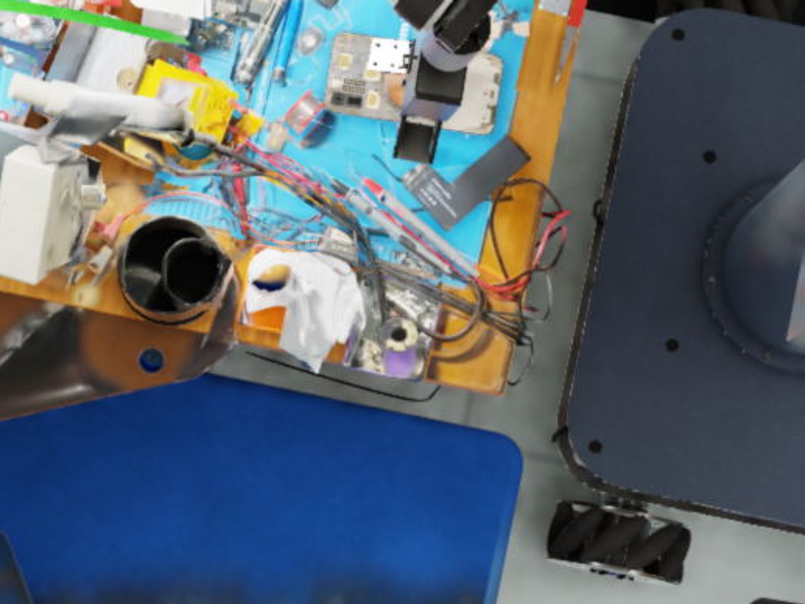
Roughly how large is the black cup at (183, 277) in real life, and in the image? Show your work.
True size ≈ 9.8 cm
Endpoints: (121, 246), (223, 297)
Apparent size = √((223 − 121)² + (297 − 246)²) = 114 px
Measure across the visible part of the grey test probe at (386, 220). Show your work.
True size ≈ 14.6 cm
Endpoints: (314, 167), (448, 266)
Apparent size = √((448 − 314)² + (266 − 167)²) = 167 px
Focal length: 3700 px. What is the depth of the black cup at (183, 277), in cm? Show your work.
Depth = focal length × true size ÷ apparent size = 3700 × 9.8 ÷ 114 = 318.1 cm
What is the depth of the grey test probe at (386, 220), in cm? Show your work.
Depth = focal length × true size ÷ apparent size = 3700 × 14.6 ÷ 167 = 323.5 cm
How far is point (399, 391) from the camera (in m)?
3.831
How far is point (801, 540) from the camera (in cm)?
382.0
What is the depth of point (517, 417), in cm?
383.0
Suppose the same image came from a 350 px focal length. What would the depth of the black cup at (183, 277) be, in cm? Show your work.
Depth = focal length × true size ÷ apparent size = 350 × 9.8 ÷ 114 = 30.1 cm
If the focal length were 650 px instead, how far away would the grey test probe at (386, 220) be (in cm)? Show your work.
Depth = focal length × true size ÷ apparent size = 650 × 14.6 ÷ 167 = 56.8 cm
